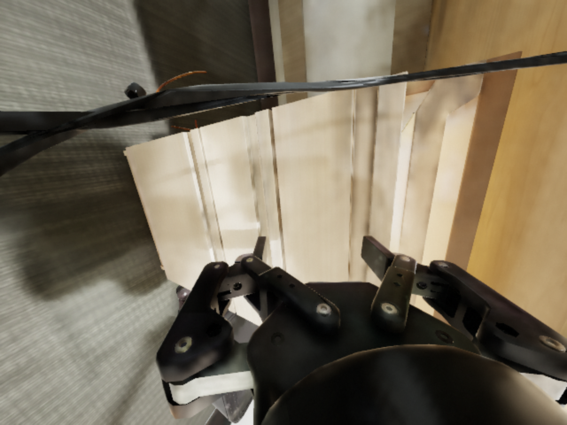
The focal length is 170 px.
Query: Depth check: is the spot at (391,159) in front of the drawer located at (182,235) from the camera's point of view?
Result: Yes
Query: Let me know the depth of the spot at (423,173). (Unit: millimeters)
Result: 158mm
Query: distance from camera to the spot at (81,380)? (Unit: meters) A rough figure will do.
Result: 0.45m
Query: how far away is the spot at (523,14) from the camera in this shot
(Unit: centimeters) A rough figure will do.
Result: 14cm
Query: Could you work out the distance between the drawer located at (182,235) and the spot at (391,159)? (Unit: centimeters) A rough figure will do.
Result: 43cm
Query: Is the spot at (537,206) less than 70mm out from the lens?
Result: No
